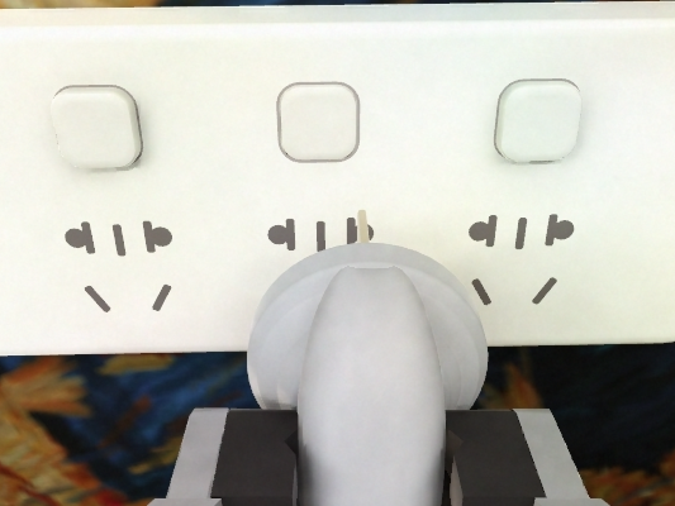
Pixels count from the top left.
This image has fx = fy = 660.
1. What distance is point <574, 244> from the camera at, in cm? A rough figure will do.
14 cm
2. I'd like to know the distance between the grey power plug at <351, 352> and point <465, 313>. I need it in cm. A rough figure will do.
2 cm
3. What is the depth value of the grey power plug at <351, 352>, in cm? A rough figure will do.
8 cm
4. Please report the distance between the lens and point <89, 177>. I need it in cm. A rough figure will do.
13 cm
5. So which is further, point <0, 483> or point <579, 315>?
point <0, 483>
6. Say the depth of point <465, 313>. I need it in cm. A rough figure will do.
9 cm
